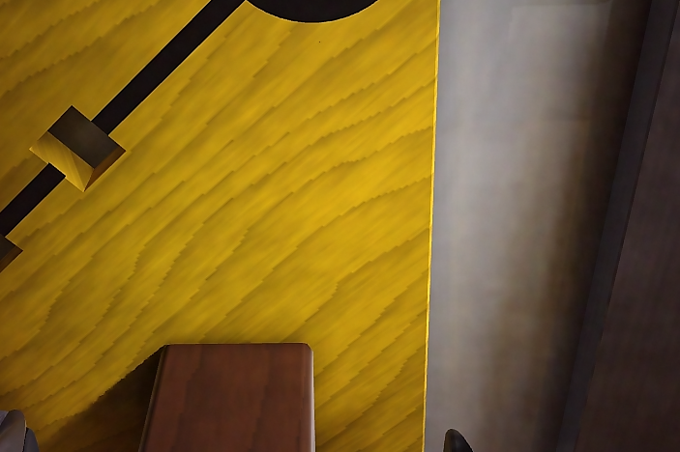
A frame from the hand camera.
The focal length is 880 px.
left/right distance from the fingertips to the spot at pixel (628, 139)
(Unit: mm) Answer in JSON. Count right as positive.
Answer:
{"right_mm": 53}
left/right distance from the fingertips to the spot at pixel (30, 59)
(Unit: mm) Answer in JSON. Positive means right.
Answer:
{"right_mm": -22}
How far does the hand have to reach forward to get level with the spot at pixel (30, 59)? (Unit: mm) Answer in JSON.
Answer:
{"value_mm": 16}
